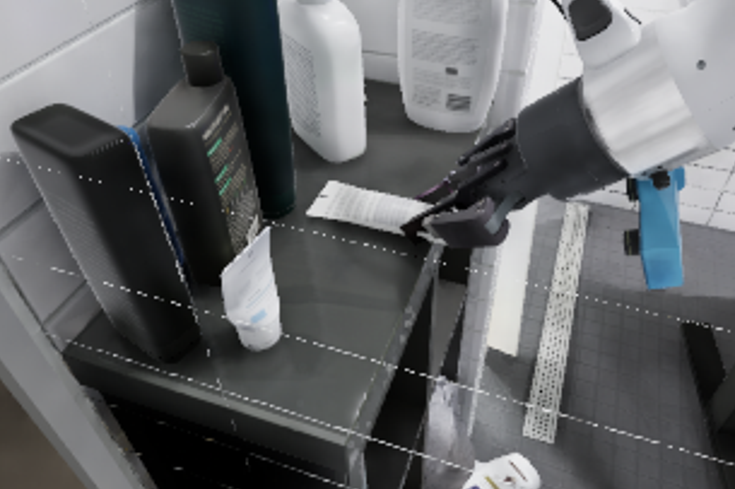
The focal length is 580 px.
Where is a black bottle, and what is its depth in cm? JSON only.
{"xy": [133, 246], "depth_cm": 32.9}
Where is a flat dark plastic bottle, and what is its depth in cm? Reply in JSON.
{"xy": [184, 152], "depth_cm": 36.2}
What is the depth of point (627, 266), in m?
1.770
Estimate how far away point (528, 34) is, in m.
0.604
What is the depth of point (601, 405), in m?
1.420
